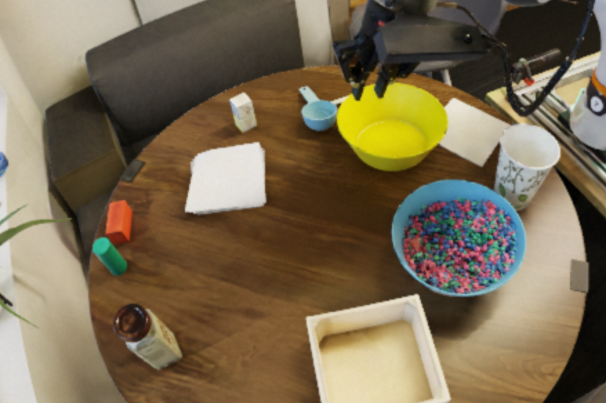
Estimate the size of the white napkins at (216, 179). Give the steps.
True span ~ 12.2 cm
Endpoints: (190, 183), (265, 173)
Span in the image = sqrt((265 - 190)**2 + (183 - 173)**2) = 76 px
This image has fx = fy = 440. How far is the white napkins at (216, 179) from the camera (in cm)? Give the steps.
Depth = focal length * true span / span in the image = 440 * 12.2 / 76 = 70.6 cm
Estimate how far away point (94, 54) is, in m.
1.520
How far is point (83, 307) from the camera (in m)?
1.181
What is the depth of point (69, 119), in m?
1.534
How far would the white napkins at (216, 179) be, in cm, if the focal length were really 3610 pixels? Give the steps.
Depth = focal length * true span / span in the image = 3610 * 12.2 / 76 = 579.5 cm
